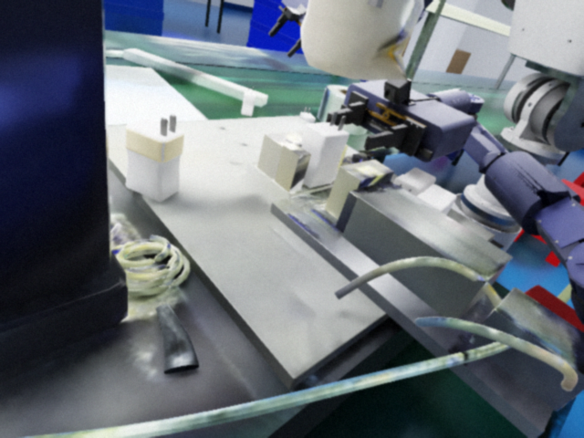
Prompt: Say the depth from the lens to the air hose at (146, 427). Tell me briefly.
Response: About 6.4 inches.

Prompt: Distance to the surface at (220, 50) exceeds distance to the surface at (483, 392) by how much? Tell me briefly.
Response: Depth difference is 57.7 inches.

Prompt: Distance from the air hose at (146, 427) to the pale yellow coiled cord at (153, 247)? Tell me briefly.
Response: roughly 6.1 inches

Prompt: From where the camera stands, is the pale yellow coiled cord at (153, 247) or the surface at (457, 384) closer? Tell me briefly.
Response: Closer: the pale yellow coiled cord at (153, 247)

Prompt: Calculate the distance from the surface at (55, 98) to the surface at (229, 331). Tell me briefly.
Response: I'd say 7.0 inches.

